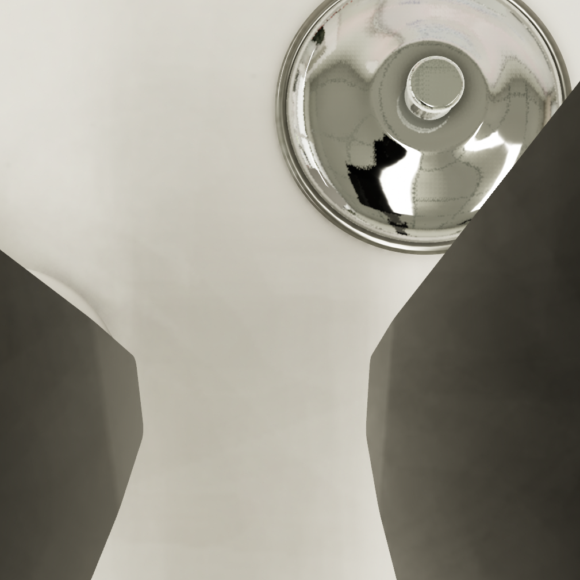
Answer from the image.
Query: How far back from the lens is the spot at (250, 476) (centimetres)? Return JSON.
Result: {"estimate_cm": 20.4}
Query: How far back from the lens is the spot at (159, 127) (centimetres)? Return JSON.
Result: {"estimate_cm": 21.3}
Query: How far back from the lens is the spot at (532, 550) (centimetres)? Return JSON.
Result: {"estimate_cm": 3.2}
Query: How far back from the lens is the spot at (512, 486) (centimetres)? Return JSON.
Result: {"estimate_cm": 3.4}
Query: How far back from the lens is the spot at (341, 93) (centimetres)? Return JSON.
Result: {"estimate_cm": 20.4}
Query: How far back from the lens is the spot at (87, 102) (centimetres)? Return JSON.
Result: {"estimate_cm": 21.4}
